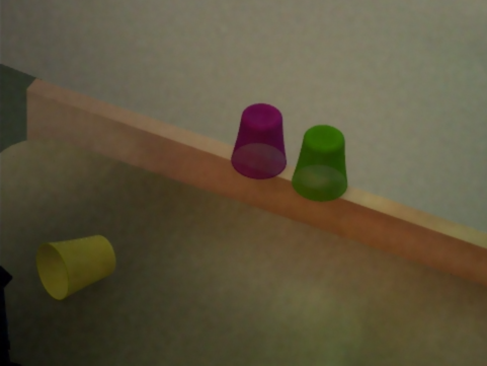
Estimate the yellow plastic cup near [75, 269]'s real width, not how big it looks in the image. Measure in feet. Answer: About 0.2ft, judging by the image.
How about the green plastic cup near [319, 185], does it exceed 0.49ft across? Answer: No
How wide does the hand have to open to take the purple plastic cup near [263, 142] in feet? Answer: Approximately 0.2ft.
